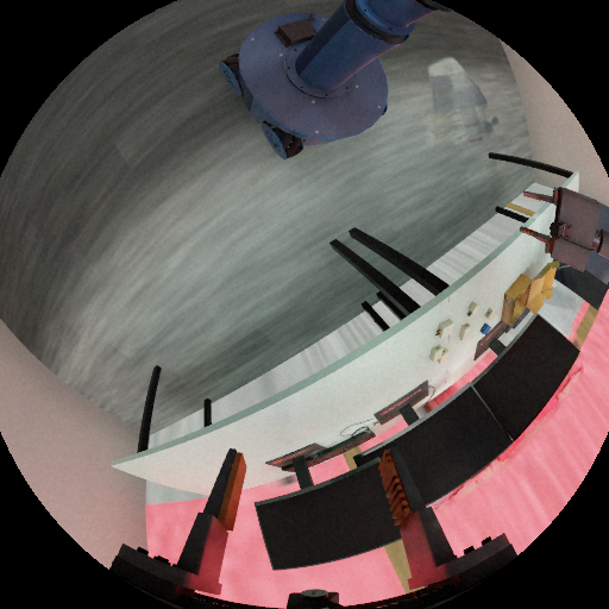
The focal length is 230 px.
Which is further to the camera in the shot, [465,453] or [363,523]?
[465,453]

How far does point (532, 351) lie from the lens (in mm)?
571

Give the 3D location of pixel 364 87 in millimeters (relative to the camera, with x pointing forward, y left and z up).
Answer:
(529, -216, 779)

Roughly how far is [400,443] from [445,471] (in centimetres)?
19.7

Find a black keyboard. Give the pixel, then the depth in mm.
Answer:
(313, 458), 762 mm

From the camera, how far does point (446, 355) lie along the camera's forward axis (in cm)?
61.0

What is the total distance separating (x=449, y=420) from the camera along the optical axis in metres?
0.59

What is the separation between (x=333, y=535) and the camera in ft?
1.42

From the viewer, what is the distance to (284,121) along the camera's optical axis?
22.15 inches

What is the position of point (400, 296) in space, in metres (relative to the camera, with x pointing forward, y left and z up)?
(0.666, -0.299, 0.024)

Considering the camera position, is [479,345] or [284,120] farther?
[479,345]

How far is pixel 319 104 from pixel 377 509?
128.7 cm

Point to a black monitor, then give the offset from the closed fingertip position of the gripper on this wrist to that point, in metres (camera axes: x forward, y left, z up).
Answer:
[292, 525], offset (0.406, 0.046, -0.652)

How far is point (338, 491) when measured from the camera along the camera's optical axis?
0.54 m

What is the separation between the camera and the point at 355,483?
0.54 metres

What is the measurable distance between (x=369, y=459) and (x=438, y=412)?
29.1 centimetres

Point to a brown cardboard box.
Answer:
(529, 289)

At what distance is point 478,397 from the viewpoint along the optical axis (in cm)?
58.3

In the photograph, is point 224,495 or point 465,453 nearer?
point 224,495

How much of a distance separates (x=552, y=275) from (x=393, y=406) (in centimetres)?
88.4
